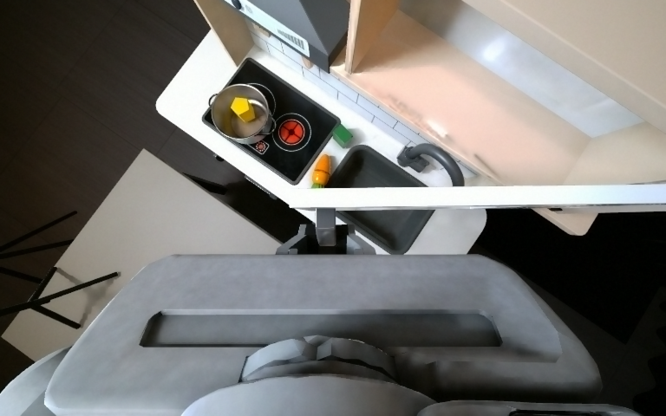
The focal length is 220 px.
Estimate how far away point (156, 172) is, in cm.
62.3
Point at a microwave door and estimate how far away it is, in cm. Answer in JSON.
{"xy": [377, 197], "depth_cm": 12.4}
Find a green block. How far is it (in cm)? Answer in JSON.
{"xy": [339, 135], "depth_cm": 47.8}
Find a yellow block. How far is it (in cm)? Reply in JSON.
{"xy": [246, 116], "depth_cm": 48.9}
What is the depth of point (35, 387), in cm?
22.3
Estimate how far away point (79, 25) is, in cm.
109.7
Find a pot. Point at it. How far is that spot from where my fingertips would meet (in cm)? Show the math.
Where the fingertips would meet: pixel (327, 230), depth ≈ 18.0 cm
Pot: pixel (246, 134), depth ≈ 51.0 cm
Forward = object depth - fingertip depth = 51.0 - 18.0 = 33.0 cm
Right of the fingertips ≈ -19.6 cm
Down from the fingertips ≈ -18.9 cm
Total distance = √(forward² + right² + down²) = √(33.0² + (-19.6)² + (-18.9)²) = 42.8 cm
